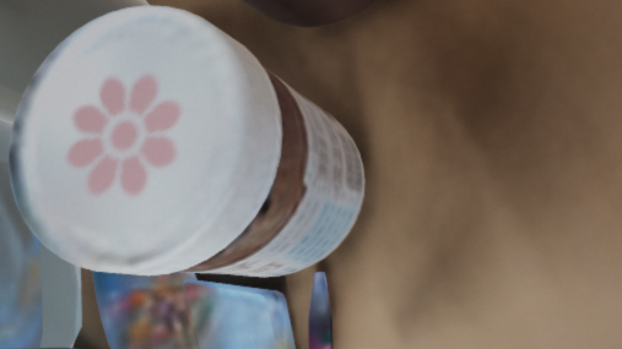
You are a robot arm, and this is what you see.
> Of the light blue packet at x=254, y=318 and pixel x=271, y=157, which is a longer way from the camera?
the light blue packet at x=254, y=318
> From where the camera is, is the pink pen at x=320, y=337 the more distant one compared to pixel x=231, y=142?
yes
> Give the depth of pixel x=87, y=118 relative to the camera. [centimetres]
Depth: 20.4 cm.
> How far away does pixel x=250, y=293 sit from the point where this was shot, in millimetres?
270 mm from the camera.
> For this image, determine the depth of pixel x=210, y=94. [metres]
Looks like 0.187 m.
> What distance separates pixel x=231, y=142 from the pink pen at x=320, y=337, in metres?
About 0.110 m apart.
